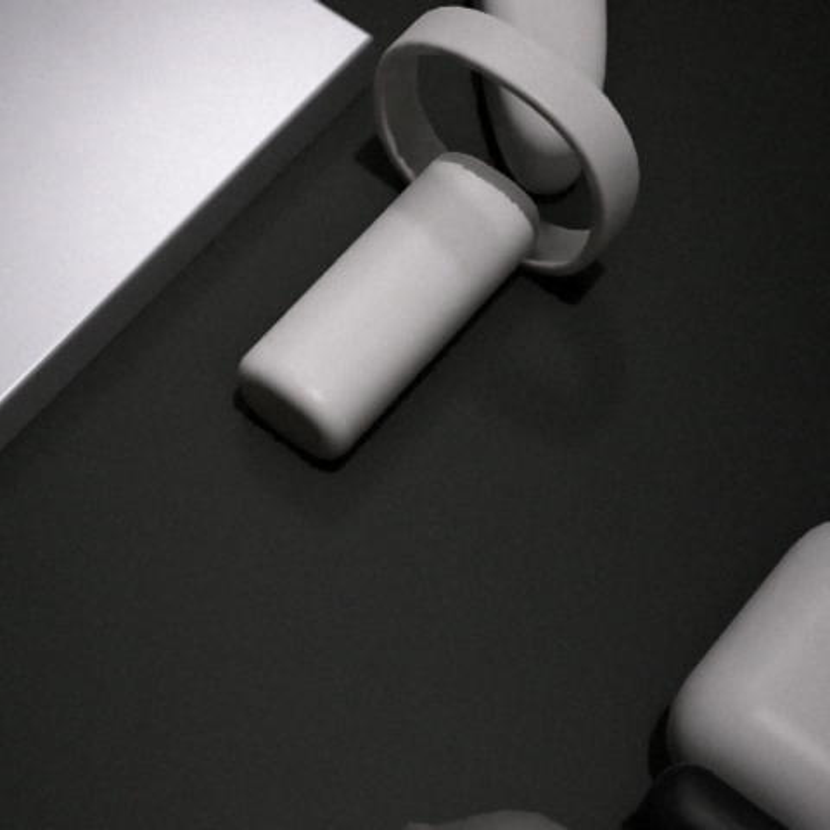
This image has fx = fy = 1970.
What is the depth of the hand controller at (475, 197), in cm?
57.9
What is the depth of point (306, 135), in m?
0.659
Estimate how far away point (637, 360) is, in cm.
62.2
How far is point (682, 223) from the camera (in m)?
0.645
